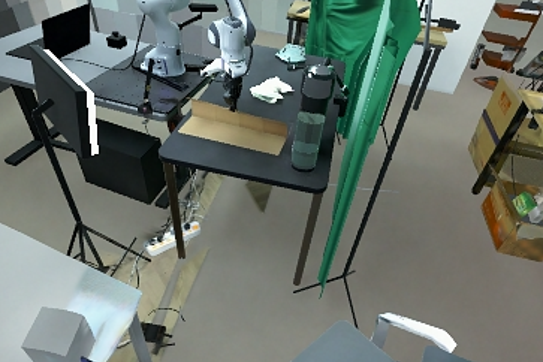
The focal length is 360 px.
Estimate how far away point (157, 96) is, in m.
1.73
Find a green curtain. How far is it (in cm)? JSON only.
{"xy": [362, 139], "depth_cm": 124.0}
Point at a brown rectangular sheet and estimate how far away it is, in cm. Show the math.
Pixel: (246, 130)
Opposite edges: (191, 116), (287, 139)
Span in the image = √((287 − 191)² + (139 − 116)²) = 99 px
Real span ≈ 45.1 cm
Depth = focal length × real span / span in the image = 360 × 45.1 / 99 = 164.0 cm
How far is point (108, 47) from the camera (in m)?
2.11
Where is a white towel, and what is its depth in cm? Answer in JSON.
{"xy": [262, 90], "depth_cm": 187.1}
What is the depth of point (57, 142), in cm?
245.3
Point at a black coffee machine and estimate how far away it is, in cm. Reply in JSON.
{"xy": [311, 97], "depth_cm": 130.9}
